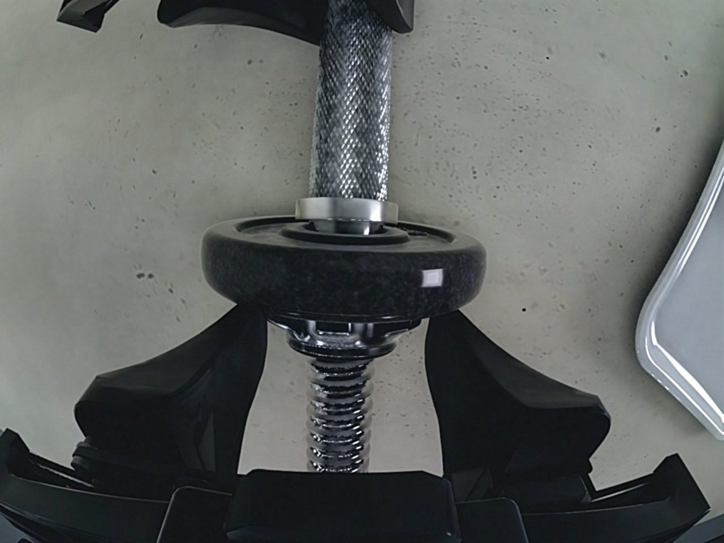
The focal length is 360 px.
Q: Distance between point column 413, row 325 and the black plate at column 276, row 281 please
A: 4.7 centimetres
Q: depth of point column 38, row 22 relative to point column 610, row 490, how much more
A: 8.9 centimetres
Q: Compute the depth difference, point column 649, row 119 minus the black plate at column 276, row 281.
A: 6.3 centimetres
